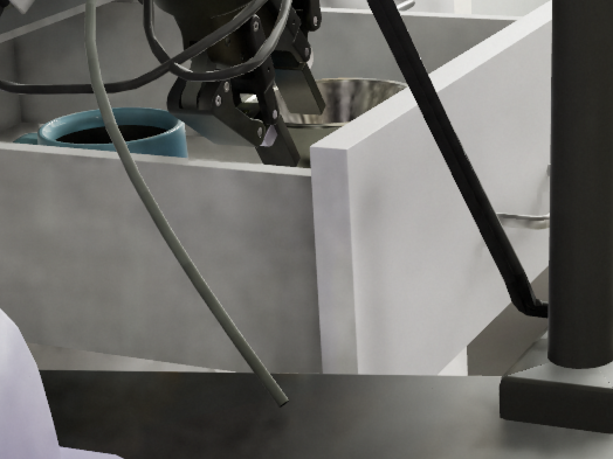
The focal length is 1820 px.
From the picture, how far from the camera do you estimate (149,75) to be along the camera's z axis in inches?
32.31

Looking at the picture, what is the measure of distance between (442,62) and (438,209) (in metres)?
0.305

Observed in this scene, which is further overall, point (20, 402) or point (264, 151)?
point (264, 151)

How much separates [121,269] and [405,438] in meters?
0.279

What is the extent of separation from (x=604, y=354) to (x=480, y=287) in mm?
284

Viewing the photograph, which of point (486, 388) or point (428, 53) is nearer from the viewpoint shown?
point (486, 388)

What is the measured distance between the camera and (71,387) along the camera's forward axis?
0.765 m

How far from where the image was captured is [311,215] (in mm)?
873

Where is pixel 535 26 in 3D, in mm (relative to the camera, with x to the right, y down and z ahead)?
(131, -116, 1038)

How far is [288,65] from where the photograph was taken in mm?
1003

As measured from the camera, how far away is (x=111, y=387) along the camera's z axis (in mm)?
762

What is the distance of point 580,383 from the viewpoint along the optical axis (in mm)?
691

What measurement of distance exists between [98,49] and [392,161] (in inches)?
20.13

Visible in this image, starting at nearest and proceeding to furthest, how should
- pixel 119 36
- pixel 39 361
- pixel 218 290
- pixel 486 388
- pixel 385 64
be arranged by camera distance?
1. pixel 486 388
2. pixel 218 290
3. pixel 39 361
4. pixel 385 64
5. pixel 119 36

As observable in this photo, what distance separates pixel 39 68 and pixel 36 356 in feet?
0.961

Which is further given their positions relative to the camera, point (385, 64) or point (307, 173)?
point (385, 64)

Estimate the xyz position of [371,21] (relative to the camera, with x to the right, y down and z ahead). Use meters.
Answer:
(0.044, -0.140, 1.221)

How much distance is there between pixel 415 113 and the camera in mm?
883

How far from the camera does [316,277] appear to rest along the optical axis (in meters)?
0.882

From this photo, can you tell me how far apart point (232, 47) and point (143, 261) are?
11.8 cm

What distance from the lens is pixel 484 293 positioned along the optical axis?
99.4 cm

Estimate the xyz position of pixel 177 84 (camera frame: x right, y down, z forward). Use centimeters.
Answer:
(-6.6, -7.4, 92.6)

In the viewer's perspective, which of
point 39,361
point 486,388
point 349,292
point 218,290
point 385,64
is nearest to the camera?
point 486,388
